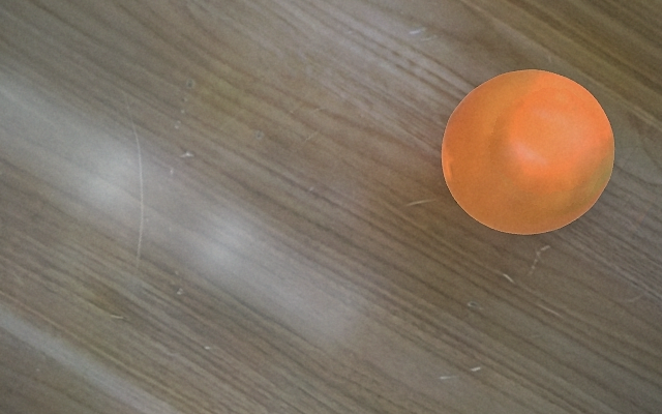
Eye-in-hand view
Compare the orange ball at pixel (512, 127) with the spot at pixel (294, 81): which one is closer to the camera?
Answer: orange ball at pixel (512, 127)
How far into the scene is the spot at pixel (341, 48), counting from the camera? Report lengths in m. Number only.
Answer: 0.301
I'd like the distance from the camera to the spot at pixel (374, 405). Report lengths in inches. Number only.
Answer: 12.1
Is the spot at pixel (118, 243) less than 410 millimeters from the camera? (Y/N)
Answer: Y.
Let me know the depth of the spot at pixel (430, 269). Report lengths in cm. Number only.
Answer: 30.6
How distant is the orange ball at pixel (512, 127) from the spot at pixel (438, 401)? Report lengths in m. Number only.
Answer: 0.160
